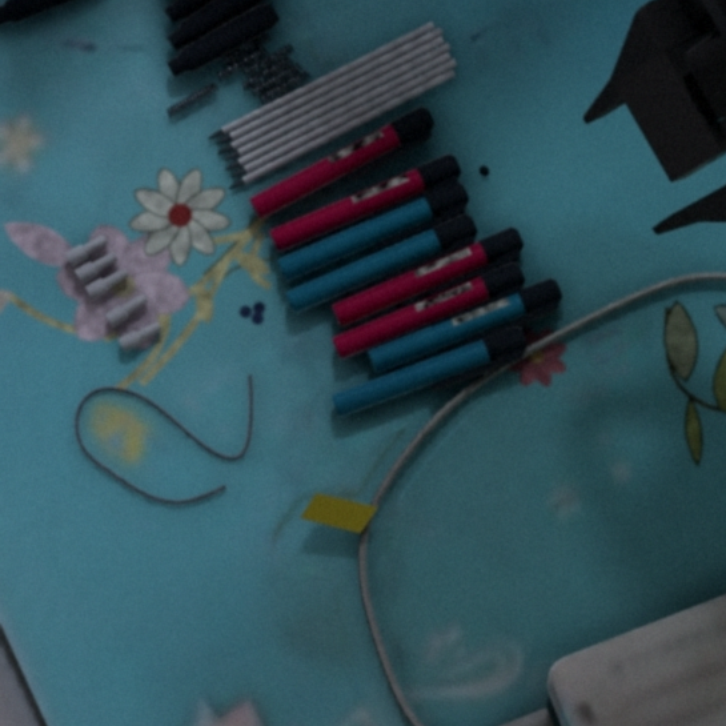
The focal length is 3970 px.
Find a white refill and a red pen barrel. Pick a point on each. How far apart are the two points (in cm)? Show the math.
White refill: at (299, 92), depth ~ 167.5 cm
Red pen barrel: at (420, 316), depth ~ 165.2 cm
Difference in the image plane ~ 10.8 cm
Depth difference = 167.5 - 165.2 = 2.3 cm
Straight-line distance = sqrt(difference in the image plane**2 + depth difference**2) = sqrt(10.8**2 + 2.3**2) = 11.0 cm
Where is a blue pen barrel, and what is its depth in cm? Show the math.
Pixel: (396, 256)
Opposite edges: (290, 305), (475, 226)
Size in the image = sqrt((475 - 290)**2 + (305 - 226)**2) = 201 px
Physical size ~ 8.4 cm
Depth = focal length * physical size / size in the image = 3970 * 8.4 / 201 = 165.9 cm
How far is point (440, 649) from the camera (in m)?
1.638
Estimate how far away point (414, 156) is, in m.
1.675
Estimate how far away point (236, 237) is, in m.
1.668
